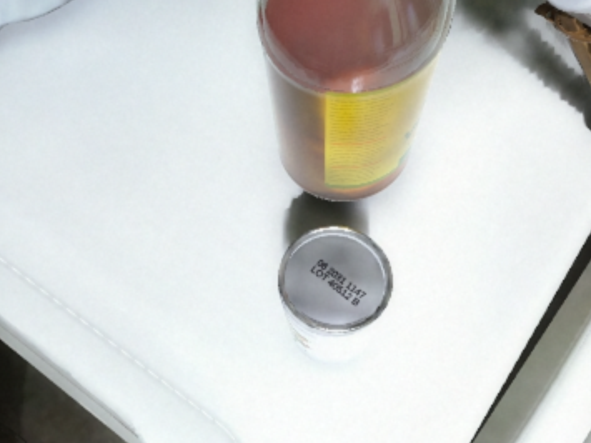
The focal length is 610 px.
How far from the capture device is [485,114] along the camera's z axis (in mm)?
344

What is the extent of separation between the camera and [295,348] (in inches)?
11.92

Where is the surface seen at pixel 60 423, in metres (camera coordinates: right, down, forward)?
(-0.470, 0.404, 1.170)

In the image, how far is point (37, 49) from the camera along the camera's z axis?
1.228ft

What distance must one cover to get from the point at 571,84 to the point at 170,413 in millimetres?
278

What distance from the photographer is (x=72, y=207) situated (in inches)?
13.13

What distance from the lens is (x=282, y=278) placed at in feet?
0.742

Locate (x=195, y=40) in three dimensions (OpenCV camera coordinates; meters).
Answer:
(-0.062, -0.111, 0.370)

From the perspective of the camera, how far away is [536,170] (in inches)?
12.97

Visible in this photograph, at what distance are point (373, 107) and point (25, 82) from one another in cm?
24.3

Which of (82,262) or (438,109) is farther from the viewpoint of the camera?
(438,109)

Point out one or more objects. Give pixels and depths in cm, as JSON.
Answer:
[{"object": "small can", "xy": [337, 313], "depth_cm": 22.5}, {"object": "amber liquid bottle", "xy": [360, 89], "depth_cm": 21.8}]

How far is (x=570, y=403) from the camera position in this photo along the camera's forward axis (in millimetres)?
289

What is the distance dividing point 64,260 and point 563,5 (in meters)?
0.258

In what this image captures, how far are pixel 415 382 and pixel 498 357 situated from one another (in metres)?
0.040

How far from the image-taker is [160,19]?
0.377m
